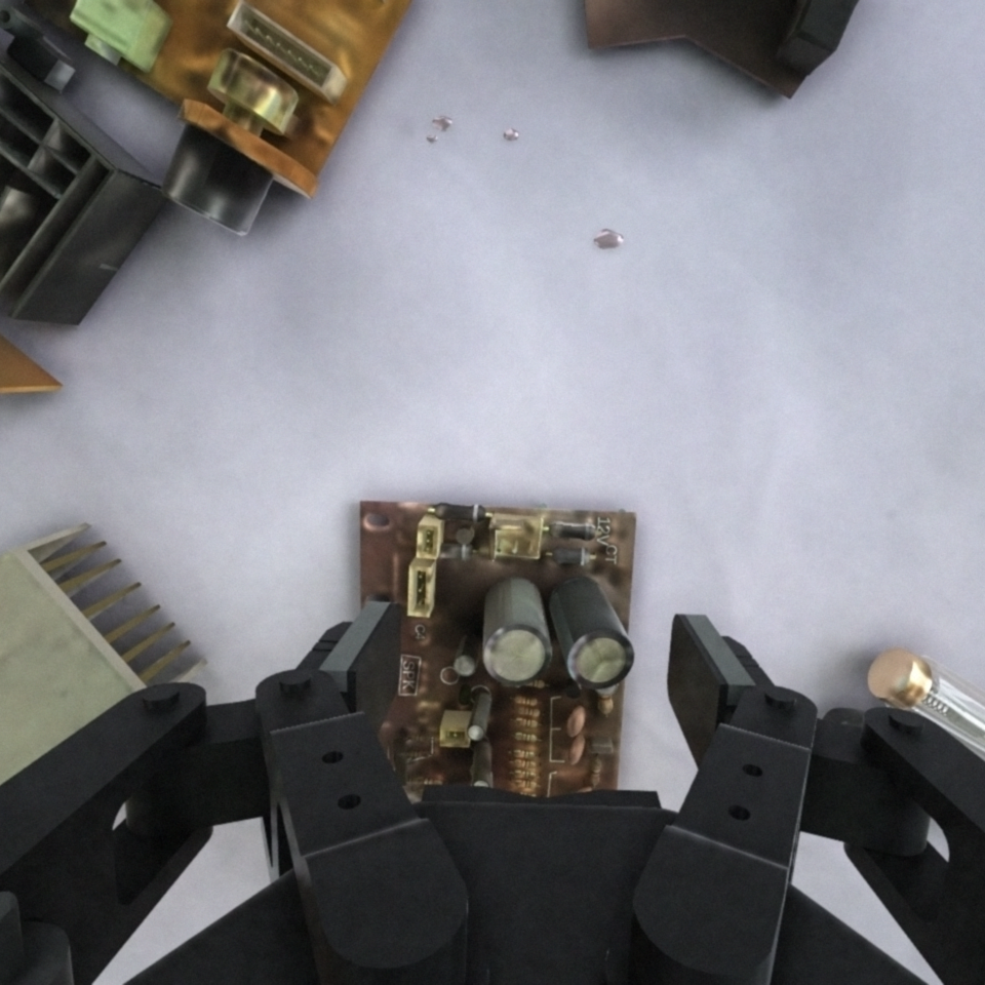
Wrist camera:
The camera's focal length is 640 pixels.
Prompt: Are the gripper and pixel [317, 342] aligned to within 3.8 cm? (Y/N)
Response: N

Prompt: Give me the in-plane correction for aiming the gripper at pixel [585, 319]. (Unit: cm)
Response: About 1 cm right and 8 cm up.

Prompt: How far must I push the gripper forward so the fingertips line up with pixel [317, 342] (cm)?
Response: Approx. 4 cm.

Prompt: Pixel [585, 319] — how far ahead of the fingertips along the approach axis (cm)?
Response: Pixel [585, 319] is 4 cm ahead.

